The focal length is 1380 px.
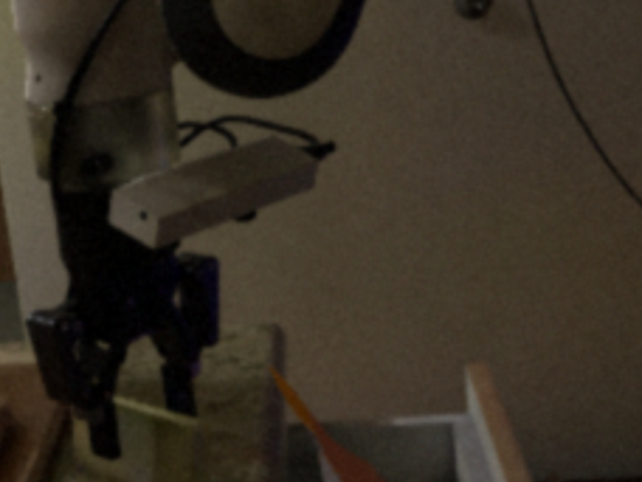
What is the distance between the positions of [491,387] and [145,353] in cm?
27.8

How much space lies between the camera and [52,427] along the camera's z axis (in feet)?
3.173

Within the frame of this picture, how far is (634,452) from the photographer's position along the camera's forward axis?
249.1cm

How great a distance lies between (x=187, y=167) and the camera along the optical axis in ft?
2.542

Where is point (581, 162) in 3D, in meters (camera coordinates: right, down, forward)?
(0.418, -0.129, 2.344)

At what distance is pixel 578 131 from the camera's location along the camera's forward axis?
2329 mm

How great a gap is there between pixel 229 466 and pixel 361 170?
145.2 centimetres

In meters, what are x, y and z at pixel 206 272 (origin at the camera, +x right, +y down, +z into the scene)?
(-0.073, 0.020, 0.879)

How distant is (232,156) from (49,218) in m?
1.613

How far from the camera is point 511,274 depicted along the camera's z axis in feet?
7.863

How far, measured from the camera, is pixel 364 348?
7.975ft

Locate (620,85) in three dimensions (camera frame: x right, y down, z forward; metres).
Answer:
(0.472, -0.248, 2.310)

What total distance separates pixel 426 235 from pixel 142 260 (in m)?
1.595

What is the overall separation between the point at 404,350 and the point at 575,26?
609mm

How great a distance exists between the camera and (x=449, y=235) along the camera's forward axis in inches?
93.53

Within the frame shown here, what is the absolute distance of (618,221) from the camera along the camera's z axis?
2.373m

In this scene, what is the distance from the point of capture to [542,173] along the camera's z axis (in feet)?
7.704
